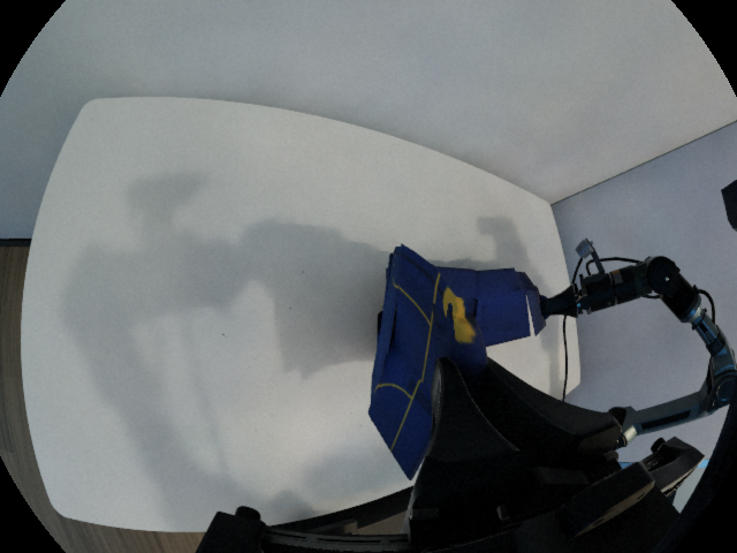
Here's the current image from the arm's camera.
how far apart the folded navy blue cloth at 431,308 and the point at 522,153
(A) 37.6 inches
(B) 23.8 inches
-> (B) 23.8 inches
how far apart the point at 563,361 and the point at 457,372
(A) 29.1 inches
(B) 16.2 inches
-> (A) 29.1 inches
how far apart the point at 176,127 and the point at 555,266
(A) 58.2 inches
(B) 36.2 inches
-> (B) 36.2 inches
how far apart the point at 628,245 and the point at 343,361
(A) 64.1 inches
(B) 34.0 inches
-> (B) 34.0 inches
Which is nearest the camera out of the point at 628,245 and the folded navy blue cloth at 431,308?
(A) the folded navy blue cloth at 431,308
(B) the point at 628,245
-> (A) the folded navy blue cloth at 431,308
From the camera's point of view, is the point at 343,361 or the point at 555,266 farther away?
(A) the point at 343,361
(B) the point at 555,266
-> (B) the point at 555,266
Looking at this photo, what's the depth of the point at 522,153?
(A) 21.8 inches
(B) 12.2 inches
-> (A) 21.8 inches
